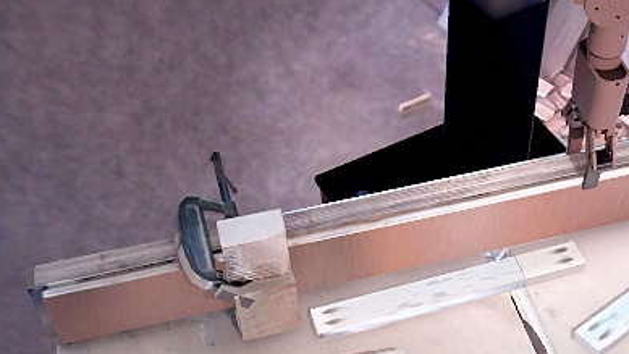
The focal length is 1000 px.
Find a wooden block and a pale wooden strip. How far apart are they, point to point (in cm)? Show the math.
Wooden block: at (261, 270), depth ≈ 127.7 cm
Pale wooden strip: at (411, 303), depth ≈ 135.7 cm
Offset across the image ≈ 20.3 cm
Depth offset = 135.7 - 127.7 = 8.0 cm
Distance = √(offset across the image² + depth offset²) = √(20.3² + 8.0²) = 21.8 cm
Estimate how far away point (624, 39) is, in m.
1.190
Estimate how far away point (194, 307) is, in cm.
137.7
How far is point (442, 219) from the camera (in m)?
1.356
